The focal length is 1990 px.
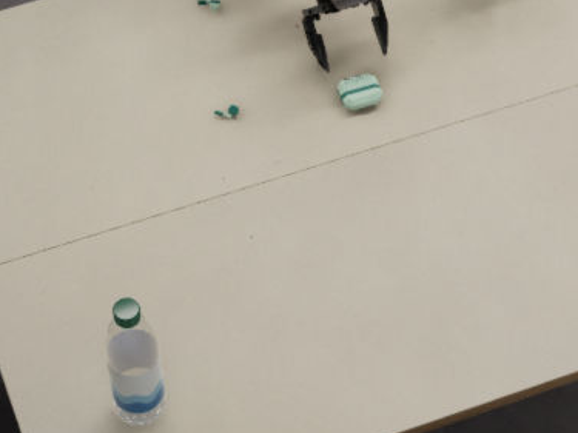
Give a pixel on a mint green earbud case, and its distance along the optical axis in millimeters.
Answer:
[364,88], 2626 millimeters

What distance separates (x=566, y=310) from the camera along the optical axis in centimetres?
245.5

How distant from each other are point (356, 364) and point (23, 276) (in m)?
0.433

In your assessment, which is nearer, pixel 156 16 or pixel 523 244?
pixel 523 244

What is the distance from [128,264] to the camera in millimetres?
2498

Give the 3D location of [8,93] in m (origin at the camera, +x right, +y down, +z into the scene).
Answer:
(-0.374, -0.164, 2.652)

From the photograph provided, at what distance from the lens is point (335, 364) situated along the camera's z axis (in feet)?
7.927

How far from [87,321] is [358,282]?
33.9cm

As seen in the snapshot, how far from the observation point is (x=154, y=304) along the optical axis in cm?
246.5

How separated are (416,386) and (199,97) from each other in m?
0.516

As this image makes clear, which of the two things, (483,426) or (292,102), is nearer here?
(292,102)

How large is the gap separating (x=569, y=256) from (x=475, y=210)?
0.440 ft

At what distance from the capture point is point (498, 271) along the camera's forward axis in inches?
97.93

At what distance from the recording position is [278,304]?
2.464 metres

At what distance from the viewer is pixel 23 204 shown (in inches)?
100.44

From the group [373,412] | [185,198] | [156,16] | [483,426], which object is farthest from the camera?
[483,426]

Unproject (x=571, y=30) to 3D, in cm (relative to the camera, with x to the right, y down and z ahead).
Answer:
(38.3, -25.3, 270.7)

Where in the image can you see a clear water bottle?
(136, 381)

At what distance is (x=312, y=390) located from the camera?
7.862 feet
